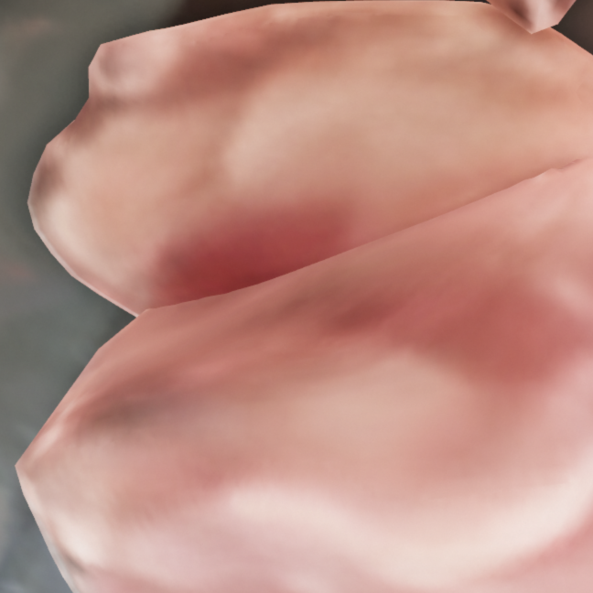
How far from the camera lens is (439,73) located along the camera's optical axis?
0.323ft

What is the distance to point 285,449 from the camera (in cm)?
8.6

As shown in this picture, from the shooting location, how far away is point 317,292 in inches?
4.12

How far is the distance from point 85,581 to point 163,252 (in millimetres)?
31

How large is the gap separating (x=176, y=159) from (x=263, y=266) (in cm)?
1.3

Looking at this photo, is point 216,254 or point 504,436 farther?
point 216,254

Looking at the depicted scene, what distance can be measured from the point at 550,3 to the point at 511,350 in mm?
28

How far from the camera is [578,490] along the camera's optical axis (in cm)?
7.6

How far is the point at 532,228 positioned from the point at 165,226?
0.126 feet

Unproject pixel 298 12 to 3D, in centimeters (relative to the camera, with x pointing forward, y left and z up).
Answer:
(10.3, 0.0, 2.5)

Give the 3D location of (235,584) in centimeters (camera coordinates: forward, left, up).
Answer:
(9.0, 0.4, -2.1)

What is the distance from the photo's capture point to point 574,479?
7.7 cm

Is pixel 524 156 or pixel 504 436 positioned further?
pixel 524 156

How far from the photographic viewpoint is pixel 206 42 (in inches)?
4.21

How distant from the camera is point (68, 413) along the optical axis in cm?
10.4

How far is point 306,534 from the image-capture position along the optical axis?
8.4 centimetres

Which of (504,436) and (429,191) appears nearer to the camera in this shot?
(504,436)
